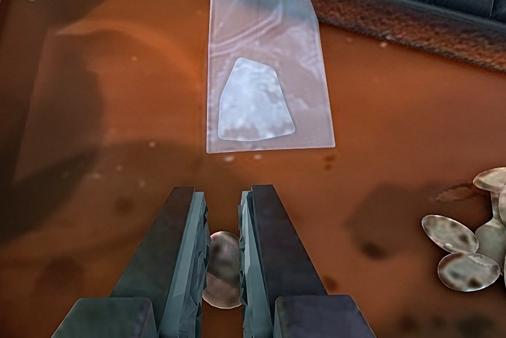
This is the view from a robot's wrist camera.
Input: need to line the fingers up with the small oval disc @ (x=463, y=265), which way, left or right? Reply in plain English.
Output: I'd say right.
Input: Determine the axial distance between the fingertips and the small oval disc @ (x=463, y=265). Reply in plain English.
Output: The small oval disc @ (x=463, y=265): 27 mm.
